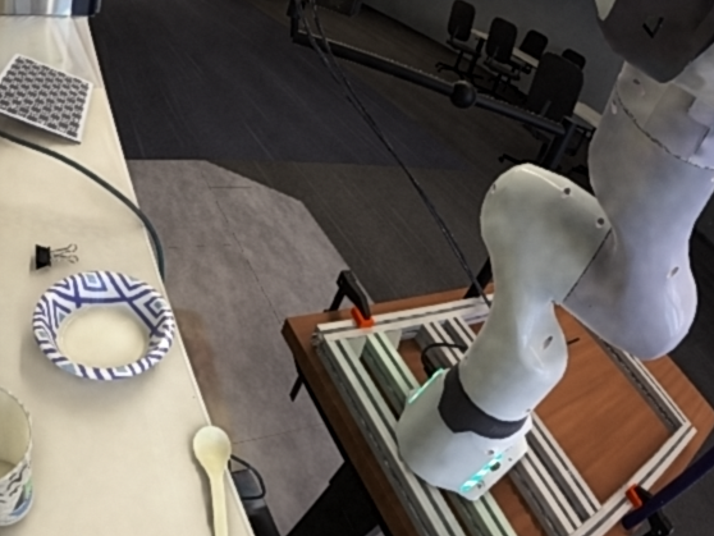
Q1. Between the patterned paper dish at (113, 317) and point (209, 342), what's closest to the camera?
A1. patterned paper dish at (113, 317)

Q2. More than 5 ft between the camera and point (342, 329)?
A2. nope

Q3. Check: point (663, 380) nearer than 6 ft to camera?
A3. yep

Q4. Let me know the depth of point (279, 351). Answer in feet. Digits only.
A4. 5.7

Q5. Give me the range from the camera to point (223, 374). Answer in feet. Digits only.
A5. 5.1

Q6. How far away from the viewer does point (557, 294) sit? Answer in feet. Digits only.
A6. 1.5

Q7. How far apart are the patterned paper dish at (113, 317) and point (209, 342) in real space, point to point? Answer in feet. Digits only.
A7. 3.8

